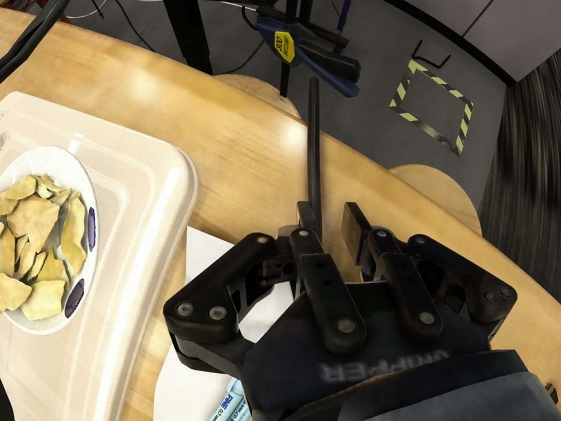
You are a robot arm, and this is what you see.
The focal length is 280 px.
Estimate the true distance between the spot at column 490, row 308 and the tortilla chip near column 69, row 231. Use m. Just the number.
0.231
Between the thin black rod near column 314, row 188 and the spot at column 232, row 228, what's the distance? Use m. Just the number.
0.061
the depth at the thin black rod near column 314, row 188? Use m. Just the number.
0.185
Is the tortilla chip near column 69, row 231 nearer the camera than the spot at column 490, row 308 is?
no
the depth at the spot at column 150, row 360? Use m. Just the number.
0.166
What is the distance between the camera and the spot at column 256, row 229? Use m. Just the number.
0.187
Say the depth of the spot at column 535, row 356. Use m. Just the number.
0.175
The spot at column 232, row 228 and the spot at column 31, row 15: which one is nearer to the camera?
spot at column 232, row 228
